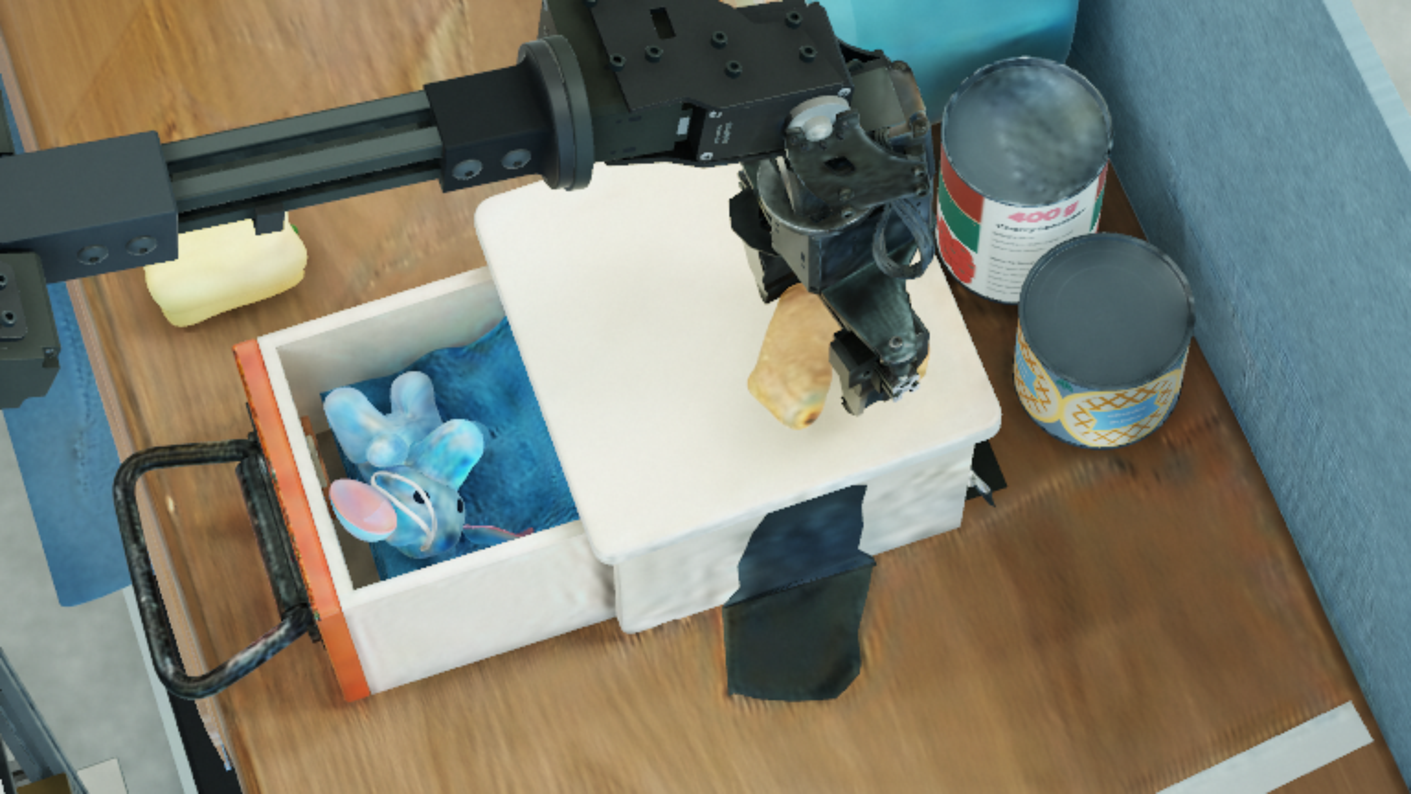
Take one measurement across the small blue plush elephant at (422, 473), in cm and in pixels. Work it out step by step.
Actual size ≈ 6.9 cm
Edges: (399, 374), (441, 552)
Apparent size = √((441 - 399)² + (552 - 374)²) = 183 px
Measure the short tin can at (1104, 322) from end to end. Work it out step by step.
Actual size ≈ 8.2 cm
Edges: (1080, 446), (1122, 234)
Apparent size = √((1122 - 1080)² + (446 - 234)²) = 216 px
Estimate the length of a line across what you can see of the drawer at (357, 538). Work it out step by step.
Actual size ≈ 13.7 cm
Edges: (290, 327), (404, 683)
Apparent size = √((404 - 290)² + (683 - 327)²) = 374 px
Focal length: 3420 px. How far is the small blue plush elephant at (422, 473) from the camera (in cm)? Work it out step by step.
Distance from the camera = focal length · actual size / apparent size = 3420 · 6.9 / 183 = 129.0 cm
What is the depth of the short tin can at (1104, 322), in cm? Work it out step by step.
Distance from the camera = focal length · actual size / apparent size = 3420 · 8.2 / 216 = 129.8 cm
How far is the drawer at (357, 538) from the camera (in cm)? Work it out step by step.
Distance from the camera = focal length · actual size / apparent size = 3420 · 13.7 / 374 = 125.3 cm
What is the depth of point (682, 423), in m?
1.189
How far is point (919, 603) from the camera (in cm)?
126.6
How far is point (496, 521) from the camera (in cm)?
123.9
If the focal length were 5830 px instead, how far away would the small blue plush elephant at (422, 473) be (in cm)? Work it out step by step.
Distance from the camera = focal length · actual size / apparent size = 5830 · 6.9 / 183 = 219.8 cm
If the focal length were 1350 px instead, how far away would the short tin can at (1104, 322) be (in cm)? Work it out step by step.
Distance from the camera = focal length · actual size / apparent size = 1350 · 8.2 / 216 = 51.2 cm
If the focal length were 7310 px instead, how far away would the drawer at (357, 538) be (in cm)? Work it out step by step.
Distance from the camera = focal length · actual size / apparent size = 7310 · 13.7 / 374 = 267.8 cm
